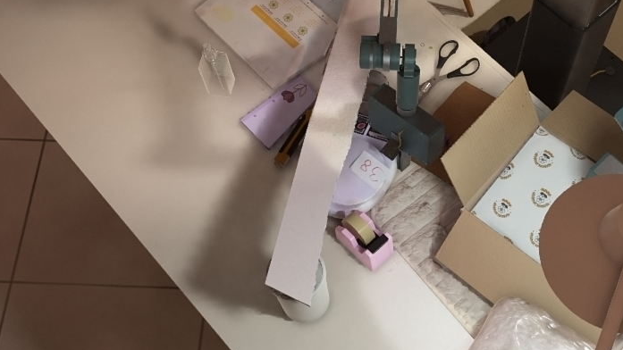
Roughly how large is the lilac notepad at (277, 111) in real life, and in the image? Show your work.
Physical size ~ 15.9 cm
Endpoints: (254, 135), (307, 83)
Size in pixels = sqrt((307 - 254)**2 + (135 - 83)**2) = 74 px
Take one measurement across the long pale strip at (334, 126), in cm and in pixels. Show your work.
Physical size ~ 8.7 cm
Endpoints: (309, 120), (353, 131)
Size in pixels = sqrt((353 - 309)**2 + (131 - 120)**2) = 45 px
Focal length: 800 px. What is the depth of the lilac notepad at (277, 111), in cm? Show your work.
Depth = focal length * physical size / size in pixels = 800 * 15.9 / 74 = 171.9 cm
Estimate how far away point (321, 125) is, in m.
1.501
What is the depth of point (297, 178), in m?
1.427
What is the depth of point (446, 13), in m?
2.656
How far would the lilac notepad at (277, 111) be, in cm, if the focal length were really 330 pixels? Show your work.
Depth = focal length * physical size / size in pixels = 330 * 15.9 / 74 = 70.9 cm
